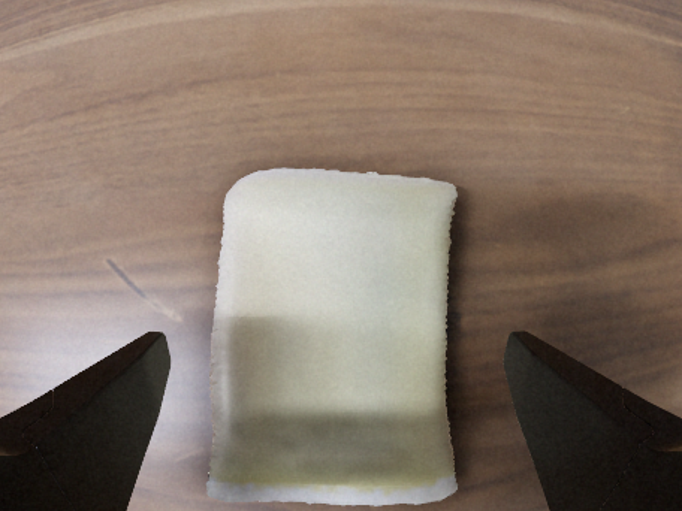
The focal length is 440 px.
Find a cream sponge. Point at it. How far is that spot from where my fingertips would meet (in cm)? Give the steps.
Where the fingertips would meet: at (337, 354), depth ≈ 10.7 cm
Cream sponge: at (305, 345), depth ≈ 13.1 cm
Forward = object depth − fingertip depth = 13.1 − 10.7 = 2.4 cm
Right of the fingertips ≈ -0.9 cm
Down from the fingertips ≈ 0.3 cm
Distance = √(forward² + right² + down²) = √(2.4² + (-0.9)² + 0.3²) = 2.6 cm
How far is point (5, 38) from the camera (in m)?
0.169
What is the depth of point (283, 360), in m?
0.129
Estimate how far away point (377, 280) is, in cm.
13.3
